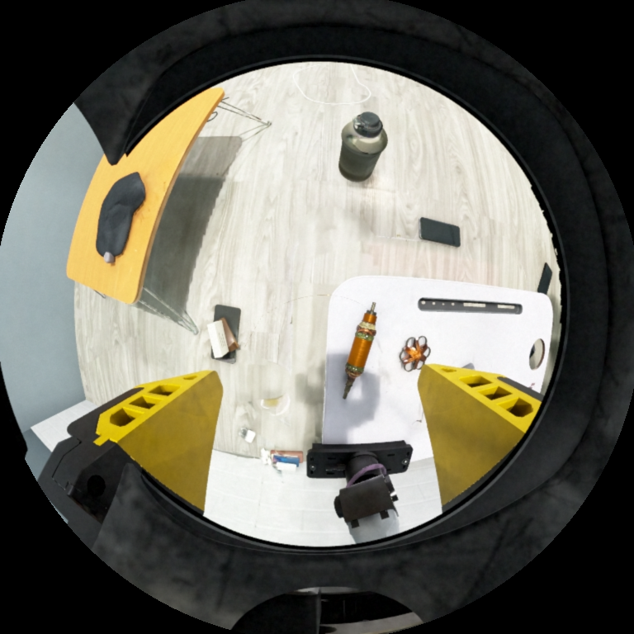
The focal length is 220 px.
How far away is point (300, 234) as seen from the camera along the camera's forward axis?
58.2cm

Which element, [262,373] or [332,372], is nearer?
[332,372]

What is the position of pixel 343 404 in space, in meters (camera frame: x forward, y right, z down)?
(0.364, 0.046, 0.151)

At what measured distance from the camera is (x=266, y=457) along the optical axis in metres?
0.613

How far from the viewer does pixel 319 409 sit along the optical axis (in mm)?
622

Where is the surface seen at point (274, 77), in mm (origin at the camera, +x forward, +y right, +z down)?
(521, -173, -977)

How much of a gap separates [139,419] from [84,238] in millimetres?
703

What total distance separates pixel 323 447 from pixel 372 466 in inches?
4.04

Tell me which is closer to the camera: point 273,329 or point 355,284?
point 355,284

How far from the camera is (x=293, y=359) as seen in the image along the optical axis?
609 mm

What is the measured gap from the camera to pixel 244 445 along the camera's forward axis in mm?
635

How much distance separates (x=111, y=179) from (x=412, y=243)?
88.0 cm

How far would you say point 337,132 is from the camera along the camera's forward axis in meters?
0.552

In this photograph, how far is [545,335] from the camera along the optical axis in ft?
1.165

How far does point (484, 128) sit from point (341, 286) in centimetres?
107.0

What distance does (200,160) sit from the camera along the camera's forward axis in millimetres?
557

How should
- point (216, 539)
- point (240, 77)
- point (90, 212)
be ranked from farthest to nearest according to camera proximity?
point (240, 77)
point (90, 212)
point (216, 539)
